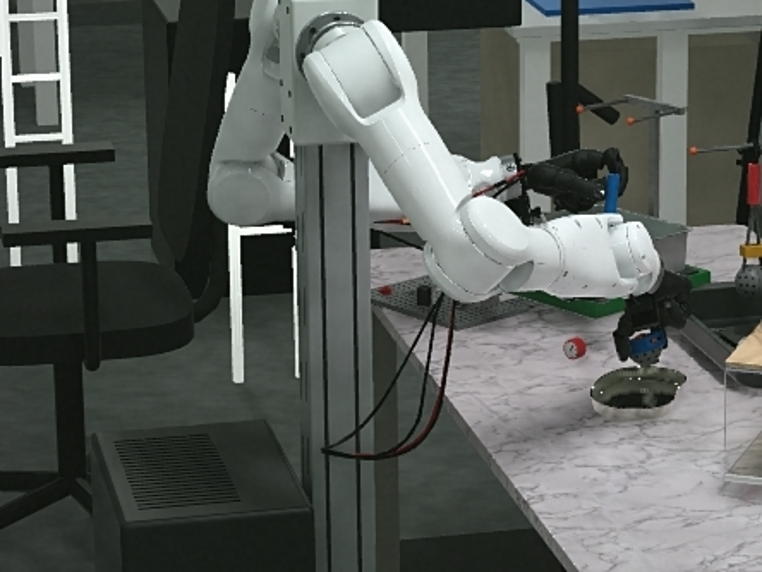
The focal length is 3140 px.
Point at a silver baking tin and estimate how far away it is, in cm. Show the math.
Pixel: (623, 392)
Edges: (590, 393), (681, 393)
Apparent span = 681 − 590 = 91 px
True span ≈ 12.8 cm
Depth = focal length × true span / apparent span = 3140 × 12.8 / 91 = 441.7 cm
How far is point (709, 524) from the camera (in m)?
3.939
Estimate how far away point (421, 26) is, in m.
5.418
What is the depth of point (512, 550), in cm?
586.6
